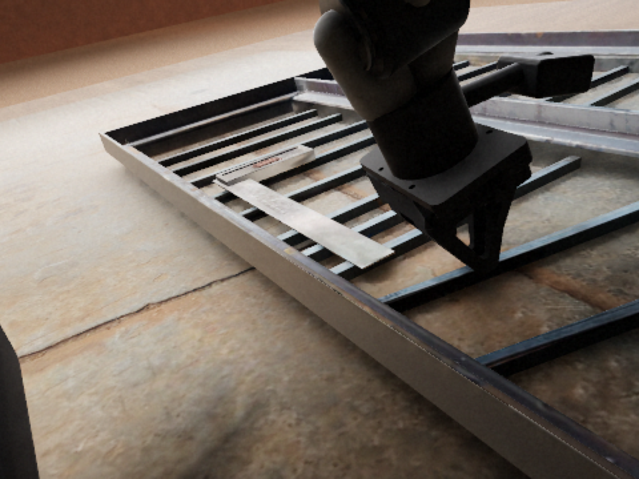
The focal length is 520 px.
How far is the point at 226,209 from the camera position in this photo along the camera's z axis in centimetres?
50.3

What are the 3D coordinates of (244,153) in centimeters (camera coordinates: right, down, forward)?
(-11.0, -12.6, 76.0)

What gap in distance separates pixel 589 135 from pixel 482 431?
0.395 m

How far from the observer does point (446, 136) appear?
28.8cm

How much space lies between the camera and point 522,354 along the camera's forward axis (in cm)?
28.7

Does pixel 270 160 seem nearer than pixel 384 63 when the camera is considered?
No

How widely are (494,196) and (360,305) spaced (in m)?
0.113

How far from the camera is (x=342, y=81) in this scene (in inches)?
10.31

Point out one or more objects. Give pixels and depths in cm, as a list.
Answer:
- grey steel try square [304,222]: 47.8 cm

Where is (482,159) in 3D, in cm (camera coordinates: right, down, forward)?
(9.0, -4.5, 28.9)

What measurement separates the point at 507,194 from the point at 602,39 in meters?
0.666

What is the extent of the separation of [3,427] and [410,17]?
0.222 m

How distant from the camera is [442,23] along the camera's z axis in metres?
0.236

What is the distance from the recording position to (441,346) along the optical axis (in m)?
0.276

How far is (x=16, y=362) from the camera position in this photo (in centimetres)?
25.1

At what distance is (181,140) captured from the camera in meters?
0.854

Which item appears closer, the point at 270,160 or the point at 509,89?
the point at 509,89

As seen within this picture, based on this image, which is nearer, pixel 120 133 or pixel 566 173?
pixel 566 173
